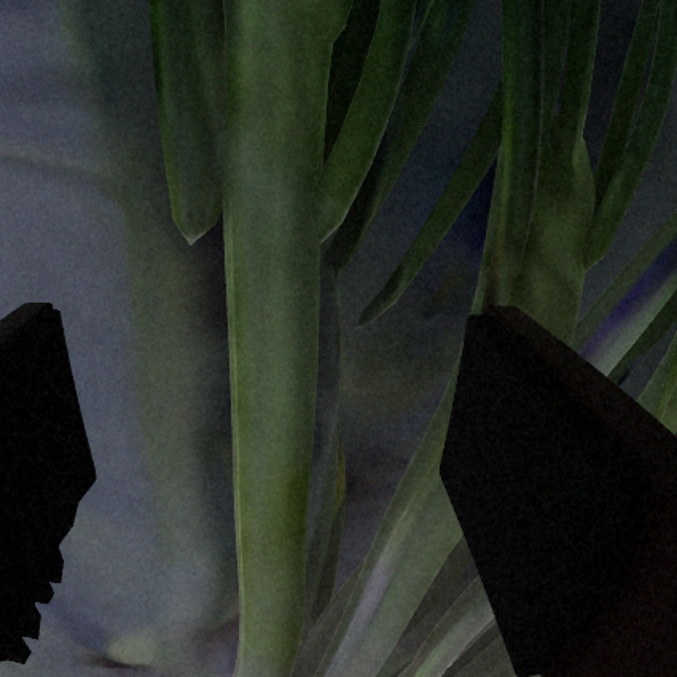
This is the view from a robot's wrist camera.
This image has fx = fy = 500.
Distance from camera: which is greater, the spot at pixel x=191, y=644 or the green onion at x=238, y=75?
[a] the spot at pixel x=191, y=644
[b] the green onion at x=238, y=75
[a] the spot at pixel x=191, y=644
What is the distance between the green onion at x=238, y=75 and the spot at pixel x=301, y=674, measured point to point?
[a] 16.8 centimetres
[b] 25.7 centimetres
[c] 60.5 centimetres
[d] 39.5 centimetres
[b] 25.7 centimetres
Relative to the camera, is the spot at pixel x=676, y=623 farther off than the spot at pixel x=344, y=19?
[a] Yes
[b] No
[b] No
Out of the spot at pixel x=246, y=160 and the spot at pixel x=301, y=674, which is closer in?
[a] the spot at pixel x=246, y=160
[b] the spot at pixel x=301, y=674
[a] the spot at pixel x=246, y=160
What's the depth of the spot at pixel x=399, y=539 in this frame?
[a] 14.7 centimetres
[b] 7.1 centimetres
[a] 14.7 centimetres
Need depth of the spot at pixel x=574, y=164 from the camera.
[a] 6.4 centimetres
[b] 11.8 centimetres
[b] 11.8 centimetres
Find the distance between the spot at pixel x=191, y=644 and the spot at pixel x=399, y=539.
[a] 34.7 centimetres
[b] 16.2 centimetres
[b] 16.2 centimetres
